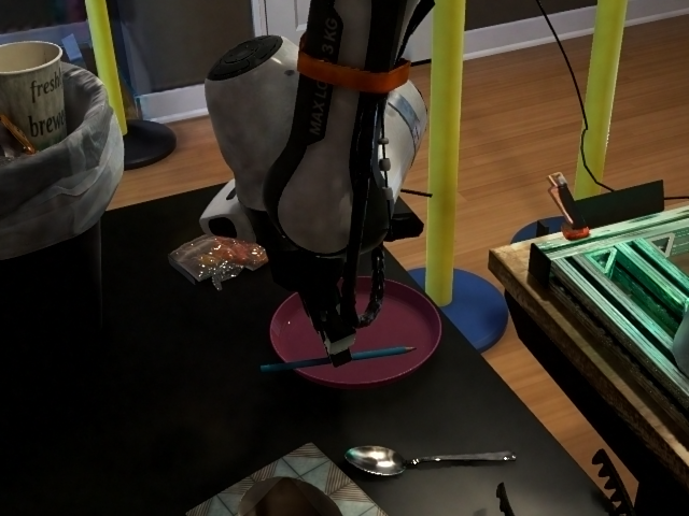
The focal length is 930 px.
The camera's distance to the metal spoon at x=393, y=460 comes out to 0.876 m.
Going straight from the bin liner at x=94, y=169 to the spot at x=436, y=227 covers 1.263 m.
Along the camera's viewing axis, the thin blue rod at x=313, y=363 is 0.957 m out.
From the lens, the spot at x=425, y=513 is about 0.826 m away.
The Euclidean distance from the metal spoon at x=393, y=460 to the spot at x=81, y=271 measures 0.372 m.
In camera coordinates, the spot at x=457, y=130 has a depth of 1.947 m.
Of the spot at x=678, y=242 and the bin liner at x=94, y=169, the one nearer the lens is the bin liner at x=94, y=169.
